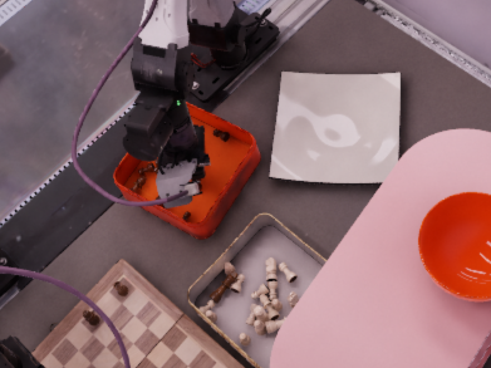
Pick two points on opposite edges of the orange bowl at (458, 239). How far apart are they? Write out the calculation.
True size ≈ 11.5 cm
Opposite edges: (475, 192), (475, 301)
Size in the image = 301 - 192 = 109 px
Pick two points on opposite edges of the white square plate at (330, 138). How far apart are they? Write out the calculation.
True size ≈ 21.2 cm
Opposite edges: (275, 126), (400, 129)
Size in the image = sqrt((400 - 275)^2 + (129 - 126)^2) = 125 px
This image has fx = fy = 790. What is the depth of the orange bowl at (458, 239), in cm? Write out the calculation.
Distance = focal length * true size / size in the image = 790 * 11.5 / 109 = 83.3 cm
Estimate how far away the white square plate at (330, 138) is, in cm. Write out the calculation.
Distance = focal length * true size / size in the image = 790 * 21.2 / 125 = 134.0 cm
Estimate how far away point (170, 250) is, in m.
1.279
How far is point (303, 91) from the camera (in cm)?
137.7
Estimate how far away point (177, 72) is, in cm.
111.1
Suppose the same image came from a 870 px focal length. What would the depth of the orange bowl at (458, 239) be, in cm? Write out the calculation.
Distance = focal length * true size / size in the image = 870 * 11.5 / 109 = 91.8 cm
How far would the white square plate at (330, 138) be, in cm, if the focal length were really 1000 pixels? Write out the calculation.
Distance = focal length * true size / size in the image = 1000 * 21.2 / 125 = 169.6 cm
